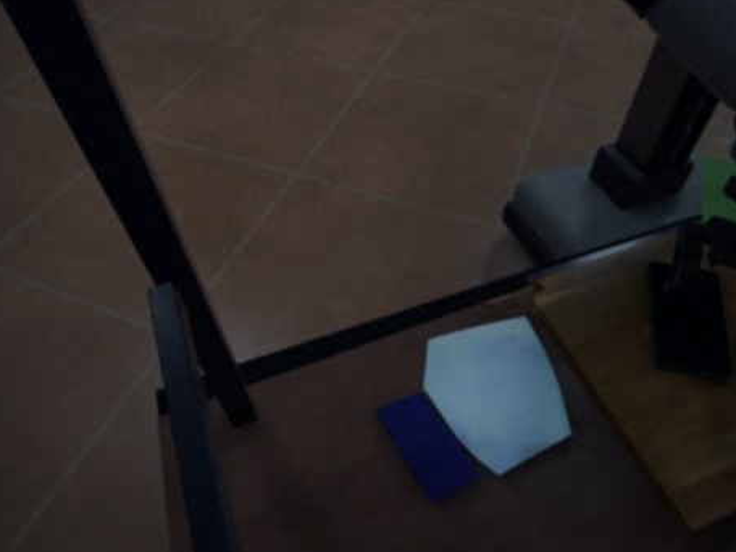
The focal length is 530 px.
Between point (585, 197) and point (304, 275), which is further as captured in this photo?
point (304, 275)

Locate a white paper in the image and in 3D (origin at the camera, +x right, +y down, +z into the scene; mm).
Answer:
[488,401], at (137, 142, 597)

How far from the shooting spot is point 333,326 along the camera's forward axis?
1203mm

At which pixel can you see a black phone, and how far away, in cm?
(690, 351), 60.3 cm

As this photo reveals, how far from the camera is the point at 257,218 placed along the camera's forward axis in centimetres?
143.2

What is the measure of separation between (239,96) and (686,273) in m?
1.607

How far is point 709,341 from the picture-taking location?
610mm

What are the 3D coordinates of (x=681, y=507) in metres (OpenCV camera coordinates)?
(0.305, 0.225, 0.508)

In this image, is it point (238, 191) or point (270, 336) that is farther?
point (238, 191)

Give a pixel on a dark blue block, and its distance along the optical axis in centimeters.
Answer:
[418,449], 56.5 centimeters

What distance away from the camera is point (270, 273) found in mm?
1309

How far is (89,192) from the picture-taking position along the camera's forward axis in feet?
4.997

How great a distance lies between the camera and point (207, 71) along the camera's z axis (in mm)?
1919

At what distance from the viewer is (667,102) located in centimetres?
96.4

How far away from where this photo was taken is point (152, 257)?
374 millimetres

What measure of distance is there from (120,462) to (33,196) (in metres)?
0.908

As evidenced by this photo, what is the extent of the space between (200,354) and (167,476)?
0.603ft

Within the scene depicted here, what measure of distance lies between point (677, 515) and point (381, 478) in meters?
0.292

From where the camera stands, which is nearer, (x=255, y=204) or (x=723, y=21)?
(x=723, y=21)

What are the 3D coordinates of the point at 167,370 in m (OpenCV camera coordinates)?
(-0.125, 0.059, 0.331)
